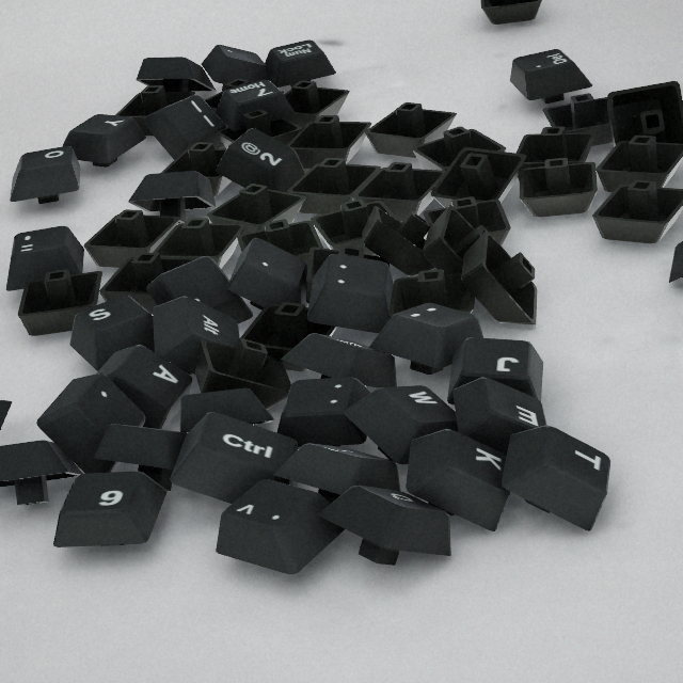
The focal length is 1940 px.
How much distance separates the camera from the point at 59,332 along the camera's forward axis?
0.449m

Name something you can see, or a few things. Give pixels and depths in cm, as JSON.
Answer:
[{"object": "loose black keycap", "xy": [381, 514], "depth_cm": 34.0}]

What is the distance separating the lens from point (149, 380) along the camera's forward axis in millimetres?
402

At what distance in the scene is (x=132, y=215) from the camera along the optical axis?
0.476 metres

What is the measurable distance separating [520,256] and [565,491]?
0.087 meters

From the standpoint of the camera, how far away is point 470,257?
16.65 inches

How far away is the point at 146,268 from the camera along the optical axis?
449 mm

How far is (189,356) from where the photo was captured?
40.9cm

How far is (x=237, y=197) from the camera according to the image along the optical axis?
48.6cm

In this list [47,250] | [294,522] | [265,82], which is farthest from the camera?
[265,82]

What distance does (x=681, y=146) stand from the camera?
47.5 cm

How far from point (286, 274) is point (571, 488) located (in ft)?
0.368

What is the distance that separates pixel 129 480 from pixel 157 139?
0.186 metres

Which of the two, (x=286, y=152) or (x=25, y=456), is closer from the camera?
(x=25, y=456)

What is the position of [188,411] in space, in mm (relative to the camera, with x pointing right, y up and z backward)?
(-30, -14, -381)

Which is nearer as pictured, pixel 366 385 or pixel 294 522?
pixel 294 522

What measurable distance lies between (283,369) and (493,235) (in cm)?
6.8

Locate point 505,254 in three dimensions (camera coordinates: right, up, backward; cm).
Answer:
(3.6, 1.9, -43.0)
